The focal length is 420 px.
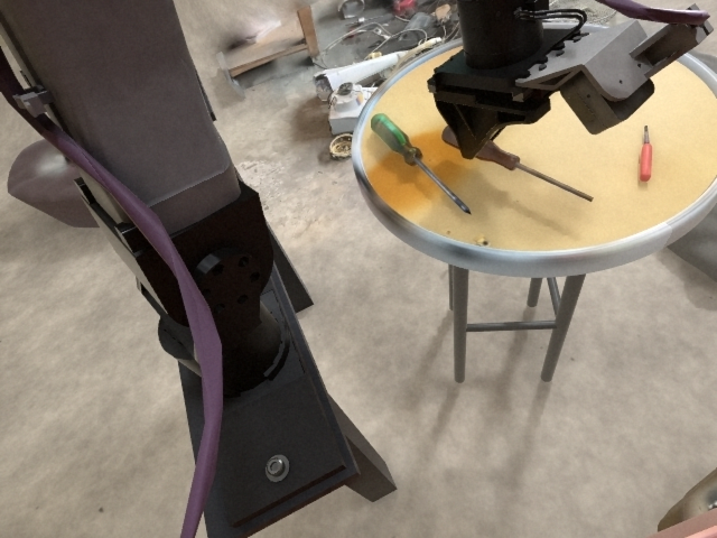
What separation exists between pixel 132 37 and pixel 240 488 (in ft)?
0.778

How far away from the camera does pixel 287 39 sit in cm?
179.7

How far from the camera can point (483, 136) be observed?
37.6 centimetres

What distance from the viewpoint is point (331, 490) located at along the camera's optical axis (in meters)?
0.257

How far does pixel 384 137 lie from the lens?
465mm

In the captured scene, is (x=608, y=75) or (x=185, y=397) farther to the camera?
(x=185, y=397)

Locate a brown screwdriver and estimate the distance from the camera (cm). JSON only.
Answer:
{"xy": [506, 158], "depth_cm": 39.1}

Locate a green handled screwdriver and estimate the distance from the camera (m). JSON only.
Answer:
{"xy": [387, 129], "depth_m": 0.463}

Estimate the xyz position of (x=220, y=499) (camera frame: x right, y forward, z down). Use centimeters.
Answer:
(-8.6, 26.1, 14.3)

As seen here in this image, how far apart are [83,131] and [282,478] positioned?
20.6cm

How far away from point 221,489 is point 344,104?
4.095ft

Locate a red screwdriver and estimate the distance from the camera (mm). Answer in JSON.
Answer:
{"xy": [645, 176], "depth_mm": 371}

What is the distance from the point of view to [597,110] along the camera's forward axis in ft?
0.863

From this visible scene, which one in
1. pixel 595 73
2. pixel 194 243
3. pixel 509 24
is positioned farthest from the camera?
pixel 509 24

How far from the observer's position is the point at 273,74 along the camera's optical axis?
5.646ft

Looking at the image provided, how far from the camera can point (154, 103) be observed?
0.158 meters

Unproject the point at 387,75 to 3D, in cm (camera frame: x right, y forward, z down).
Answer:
(10.3, 150.2, -69.4)

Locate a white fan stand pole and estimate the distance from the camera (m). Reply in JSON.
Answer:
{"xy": [385, 65], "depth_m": 1.479}

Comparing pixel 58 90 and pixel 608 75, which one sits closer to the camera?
pixel 58 90

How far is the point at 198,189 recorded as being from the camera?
18.1 centimetres

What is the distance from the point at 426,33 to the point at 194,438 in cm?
176.8
